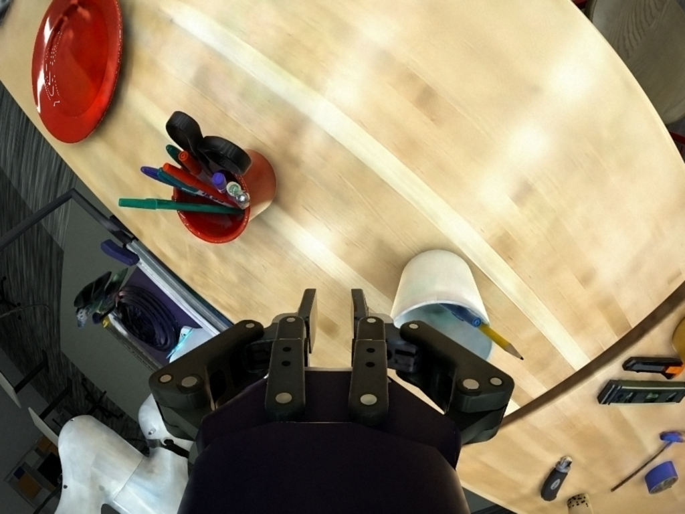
What's the straight distance from the red plate near (71, 90) over to the spot at pixel (137, 501) in millimeters?
roughly 629 mm
What's the straight distance from the black scissors near (211, 160) over to the spot at pixel (391, 142) in millimeters?
roughly 178 mm
What's the straight distance from the blue tape roll near (652, 478) over to the green pen near (172, 205) in millimeters?
roughly 1100 mm
What's the straight distance from the spot at pixel (573, 116) over to the spot at pixel (470, 68) in millimeters?
roughly 117 mm
